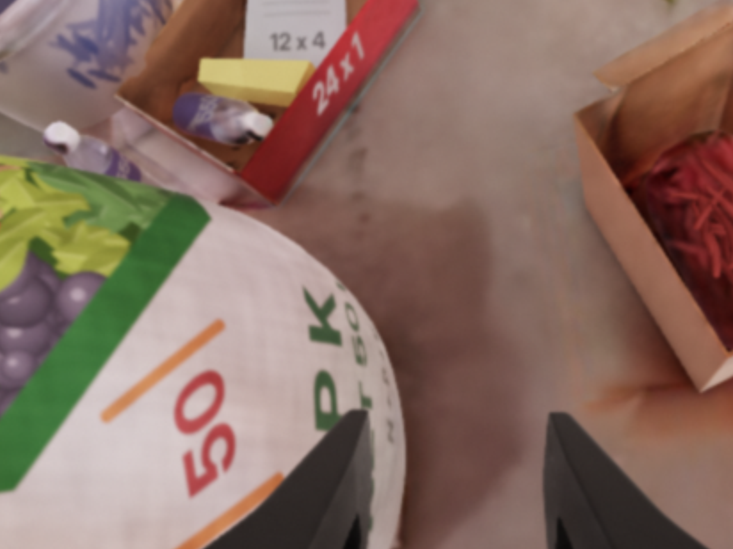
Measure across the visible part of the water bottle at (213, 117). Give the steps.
True span ≈ 5.7 cm
Opposite edges: (208, 140), (219, 96)
Span in the image = √((219 - 208)² + (140 - 96)²) = 45 px
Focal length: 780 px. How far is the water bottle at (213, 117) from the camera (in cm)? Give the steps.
Distance = focal length · true span / span in the image = 780 · 5.7 / 45 = 98.8 cm
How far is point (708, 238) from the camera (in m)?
0.766
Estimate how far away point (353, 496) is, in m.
0.096
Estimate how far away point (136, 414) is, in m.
0.418
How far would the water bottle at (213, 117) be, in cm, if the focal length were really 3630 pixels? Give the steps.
Distance = focal length · true span / span in the image = 3630 · 5.7 / 45 = 459.8 cm
